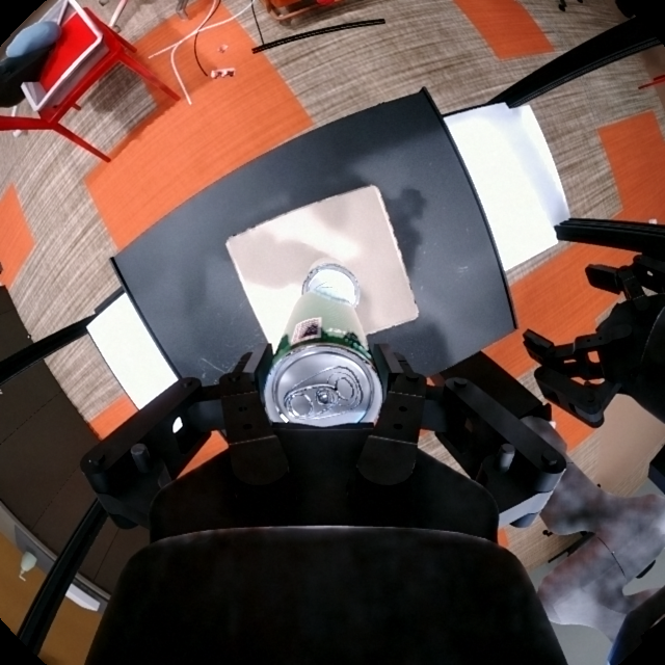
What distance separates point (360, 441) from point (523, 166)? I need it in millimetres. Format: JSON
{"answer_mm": 607}
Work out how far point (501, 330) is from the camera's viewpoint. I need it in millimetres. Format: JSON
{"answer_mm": 533}
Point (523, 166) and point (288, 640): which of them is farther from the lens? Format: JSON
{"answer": "point (523, 166)"}
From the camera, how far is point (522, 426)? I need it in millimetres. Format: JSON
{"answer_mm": 79}
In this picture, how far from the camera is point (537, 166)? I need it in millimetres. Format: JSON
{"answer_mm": 432}
